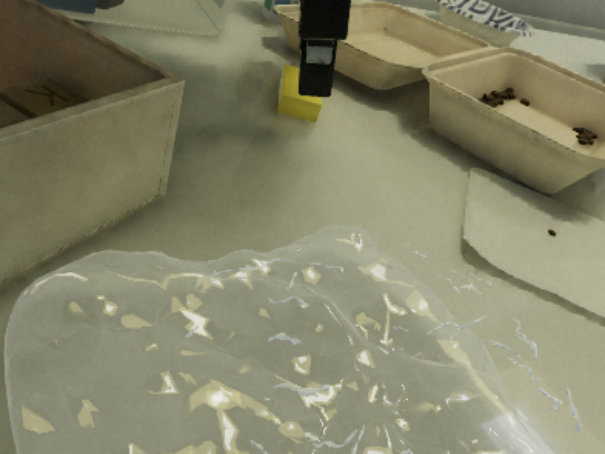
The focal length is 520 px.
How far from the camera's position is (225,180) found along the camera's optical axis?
286 millimetres

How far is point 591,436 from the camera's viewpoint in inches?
8.70

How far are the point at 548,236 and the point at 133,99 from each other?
0.271 metres

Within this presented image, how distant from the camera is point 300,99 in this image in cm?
36.5

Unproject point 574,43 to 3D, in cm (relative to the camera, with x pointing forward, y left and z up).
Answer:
(96.0, -49.0, 33.1)

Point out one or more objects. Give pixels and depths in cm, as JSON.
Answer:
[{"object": "beige takeout container", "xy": [408, 42], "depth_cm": 61.4}]

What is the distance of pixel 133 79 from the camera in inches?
8.91

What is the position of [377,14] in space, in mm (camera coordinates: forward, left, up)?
(614, -88, 249)

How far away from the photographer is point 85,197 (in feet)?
0.661

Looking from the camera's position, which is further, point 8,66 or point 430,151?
point 430,151

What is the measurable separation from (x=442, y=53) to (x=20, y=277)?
1.734 feet

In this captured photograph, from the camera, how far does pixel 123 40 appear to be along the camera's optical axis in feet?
1.286

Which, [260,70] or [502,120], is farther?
[260,70]

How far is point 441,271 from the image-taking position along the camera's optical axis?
280mm

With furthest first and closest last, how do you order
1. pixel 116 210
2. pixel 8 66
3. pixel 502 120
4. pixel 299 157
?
1. pixel 502 120
2. pixel 299 157
3. pixel 8 66
4. pixel 116 210

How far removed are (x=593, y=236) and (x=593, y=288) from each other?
6.8 cm

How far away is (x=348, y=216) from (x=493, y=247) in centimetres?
8.8

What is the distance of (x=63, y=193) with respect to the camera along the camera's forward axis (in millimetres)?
189
